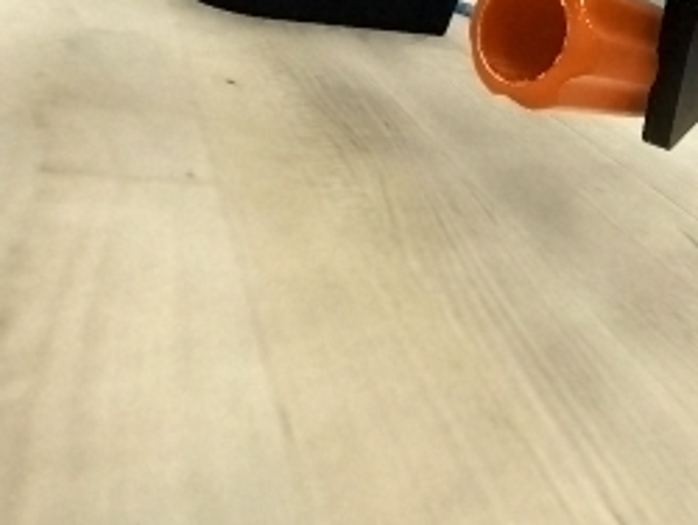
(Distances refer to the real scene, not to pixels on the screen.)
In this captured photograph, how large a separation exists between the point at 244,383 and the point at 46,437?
0.031 meters

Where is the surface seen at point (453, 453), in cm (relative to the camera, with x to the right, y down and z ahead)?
(1.9, 3.4, 12.6)

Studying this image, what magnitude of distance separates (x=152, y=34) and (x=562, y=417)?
0.270m

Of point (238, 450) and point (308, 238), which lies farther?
point (308, 238)

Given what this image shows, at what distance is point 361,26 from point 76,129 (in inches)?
9.44

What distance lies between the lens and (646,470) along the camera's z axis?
0.127m

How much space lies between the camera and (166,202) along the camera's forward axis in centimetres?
19.2

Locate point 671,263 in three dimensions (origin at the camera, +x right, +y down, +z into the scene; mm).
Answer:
(102, 1, 203)

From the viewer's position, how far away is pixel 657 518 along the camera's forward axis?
118mm

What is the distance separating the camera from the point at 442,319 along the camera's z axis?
0.161 m

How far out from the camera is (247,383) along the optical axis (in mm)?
136

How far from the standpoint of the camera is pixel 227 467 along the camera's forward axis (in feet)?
0.392

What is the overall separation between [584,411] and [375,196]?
0.099 metres

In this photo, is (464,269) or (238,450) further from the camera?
(464,269)

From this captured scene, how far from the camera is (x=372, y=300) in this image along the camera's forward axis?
6.49 inches

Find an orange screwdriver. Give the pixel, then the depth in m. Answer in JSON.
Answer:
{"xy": [584, 32], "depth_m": 0.112}

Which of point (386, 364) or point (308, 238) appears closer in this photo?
point (386, 364)

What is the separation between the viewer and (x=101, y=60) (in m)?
0.285
